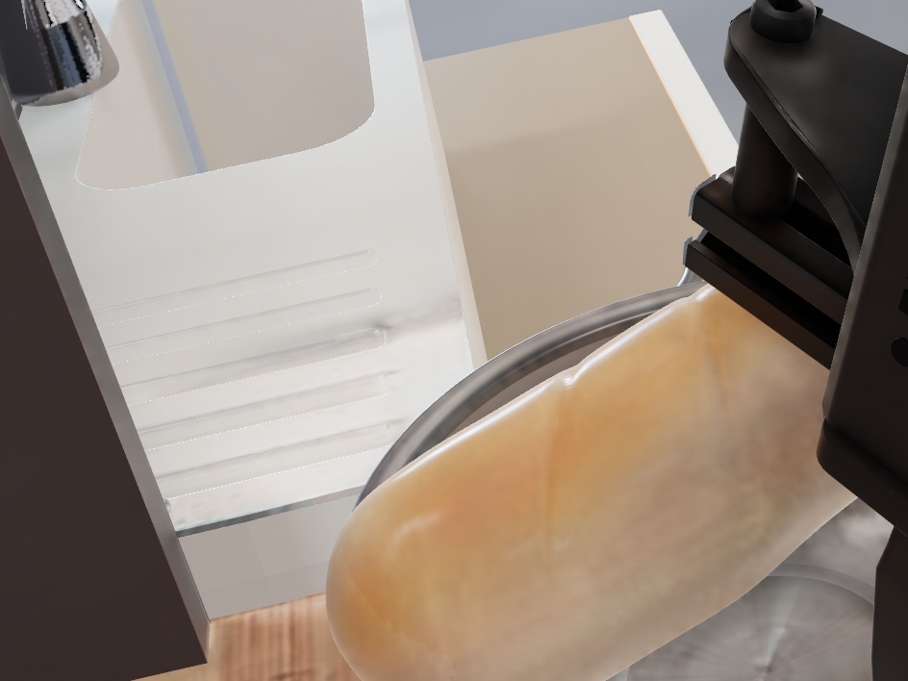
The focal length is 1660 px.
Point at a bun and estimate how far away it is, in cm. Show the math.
Position in the image: (490, 548)
Opposite edges: (516, 398), (665, 644)
Apparent size = √((665 - 516)² + (644 - 398)²) = 288 px
Real size ≈ 3.1 cm
Distance = focal length · real size / apparent size = 1660 · 3.1 / 288 = 17.9 cm
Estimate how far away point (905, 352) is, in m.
0.11
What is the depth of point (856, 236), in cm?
13.5
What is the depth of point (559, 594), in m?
0.17
